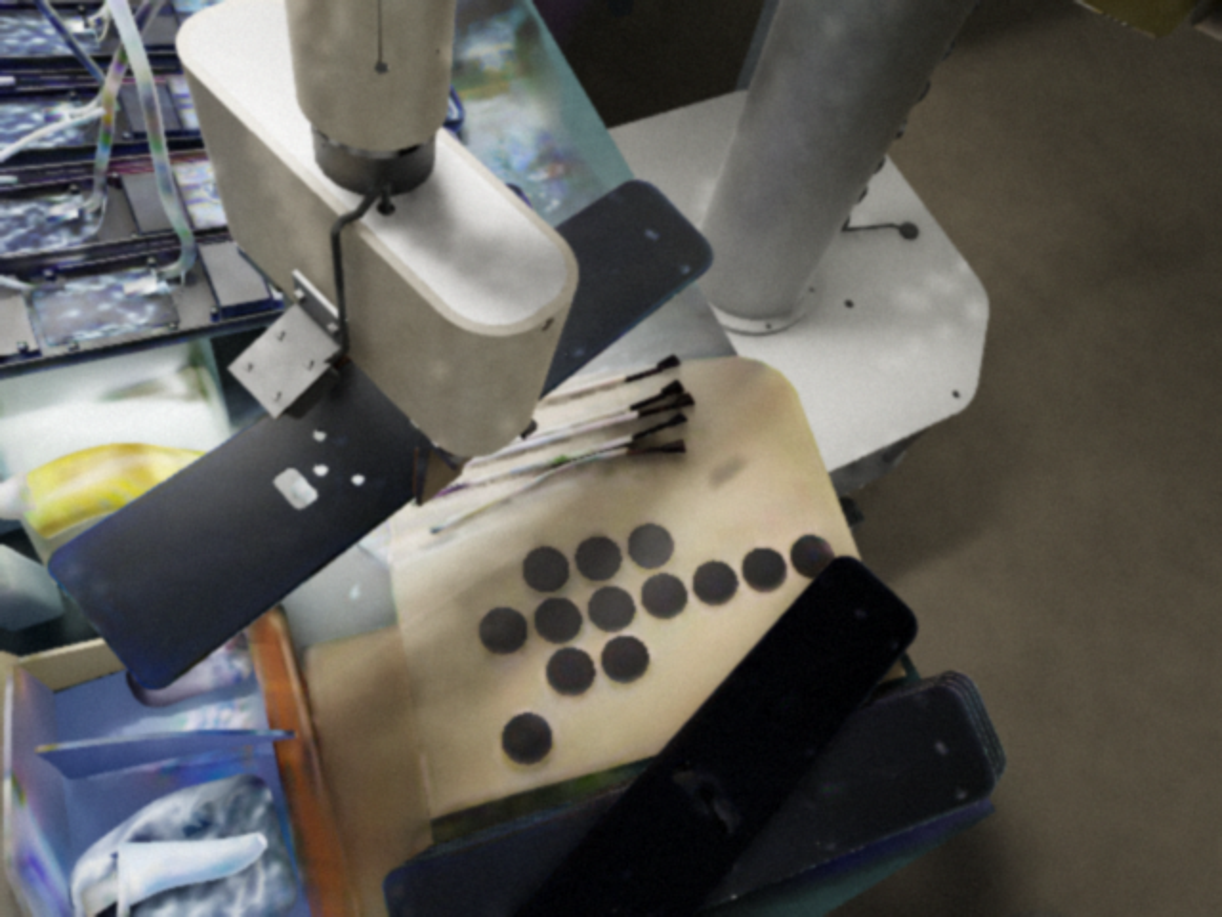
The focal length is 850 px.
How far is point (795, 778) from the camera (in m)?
0.51
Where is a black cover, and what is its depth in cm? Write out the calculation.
Location: (126, 587)
Edges: (200, 458), (299, 588)
Apparent size = sqrt((299 - 200)^2 + (588 - 458)^2) = 163 px
Actual size: about 7.3 cm
Distance = focal length * actual size / apparent size = 850 * 7.3 / 163 = 38.1 cm
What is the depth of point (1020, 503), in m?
1.49
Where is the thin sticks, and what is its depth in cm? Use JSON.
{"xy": [676, 404], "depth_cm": 61.5}
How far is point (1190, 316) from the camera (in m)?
1.71
